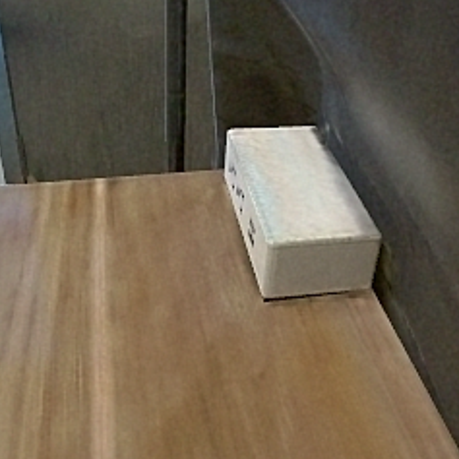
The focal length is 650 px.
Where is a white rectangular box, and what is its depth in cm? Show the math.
Pixel: (266, 183)
Opposite edges: (240, 227), (354, 191)
Apparent span = √((354 - 240)² + (227 - 191)²) = 120 px
Actual span ≈ 8.0 cm
Depth = focal length · actual span / apparent span = 650 · 8.0 / 120 = 43.3 cm
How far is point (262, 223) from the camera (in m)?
0.397
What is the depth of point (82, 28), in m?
1.670
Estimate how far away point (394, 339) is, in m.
0.384
